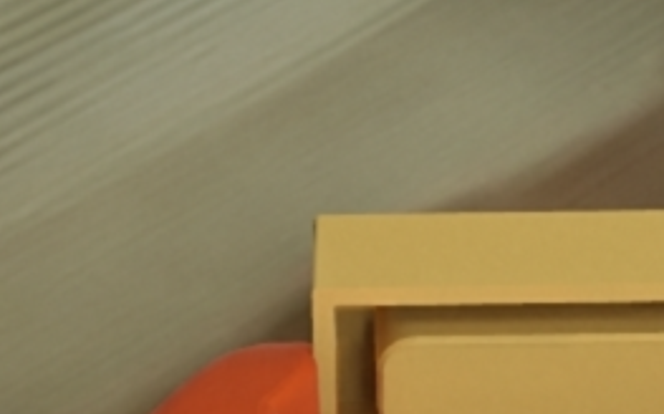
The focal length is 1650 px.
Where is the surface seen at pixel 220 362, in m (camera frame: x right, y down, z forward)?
(-0.007, 0.009, 0.101)

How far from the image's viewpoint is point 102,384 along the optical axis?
0.234 metres

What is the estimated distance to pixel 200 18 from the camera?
27.4cm

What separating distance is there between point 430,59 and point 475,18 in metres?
0.012

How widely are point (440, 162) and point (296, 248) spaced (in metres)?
0.028

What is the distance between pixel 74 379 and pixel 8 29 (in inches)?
2.67

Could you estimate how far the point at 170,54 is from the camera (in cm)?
27.0

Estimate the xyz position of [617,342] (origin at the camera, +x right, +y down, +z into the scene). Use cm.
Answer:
(1.8, 0.8, 10.2)

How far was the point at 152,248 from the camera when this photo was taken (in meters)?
0.247

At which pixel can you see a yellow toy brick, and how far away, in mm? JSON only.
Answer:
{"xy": [581, 326], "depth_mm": 103}

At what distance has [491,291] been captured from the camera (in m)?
0.100

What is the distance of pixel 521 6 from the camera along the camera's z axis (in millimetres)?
277

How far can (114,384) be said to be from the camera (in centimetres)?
23.4

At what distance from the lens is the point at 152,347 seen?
9.36 inches

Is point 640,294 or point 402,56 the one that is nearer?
point 640,294
